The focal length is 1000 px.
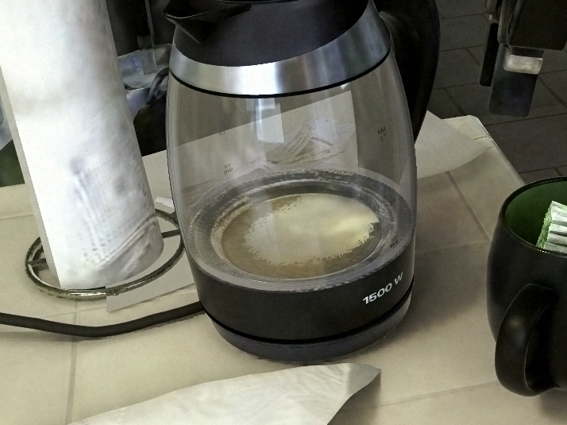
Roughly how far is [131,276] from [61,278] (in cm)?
5.0

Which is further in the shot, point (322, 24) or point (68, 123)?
point (68, 123)

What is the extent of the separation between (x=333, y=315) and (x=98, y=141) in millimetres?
208

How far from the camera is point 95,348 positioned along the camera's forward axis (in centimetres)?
69.0

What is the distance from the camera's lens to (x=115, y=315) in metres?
0.720

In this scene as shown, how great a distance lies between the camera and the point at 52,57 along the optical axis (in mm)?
662

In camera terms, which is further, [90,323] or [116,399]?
[90,323]

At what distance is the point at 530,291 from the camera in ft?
1.775

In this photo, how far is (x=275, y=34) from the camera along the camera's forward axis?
0.550m

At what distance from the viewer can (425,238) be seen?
76.3 cm

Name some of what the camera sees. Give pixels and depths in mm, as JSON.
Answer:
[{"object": "white paper towel roll", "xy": [82, 87], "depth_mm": 678}, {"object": "black mug", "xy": [529, 316], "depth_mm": 529}, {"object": "glass electric kettle", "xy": [287, 213], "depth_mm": 582}, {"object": "kettle cable", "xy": [148, 322], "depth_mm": 700}]

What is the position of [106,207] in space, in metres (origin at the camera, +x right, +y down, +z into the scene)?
(-0.125, -0.003, 0.718)

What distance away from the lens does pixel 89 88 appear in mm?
682

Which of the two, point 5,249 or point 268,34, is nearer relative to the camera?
point 268,34

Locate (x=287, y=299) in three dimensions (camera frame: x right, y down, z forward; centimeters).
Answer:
(0.2, 5.4, 61.5)

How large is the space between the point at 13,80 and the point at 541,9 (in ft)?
1.211

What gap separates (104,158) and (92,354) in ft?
0.444

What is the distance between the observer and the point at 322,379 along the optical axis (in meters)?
0.607
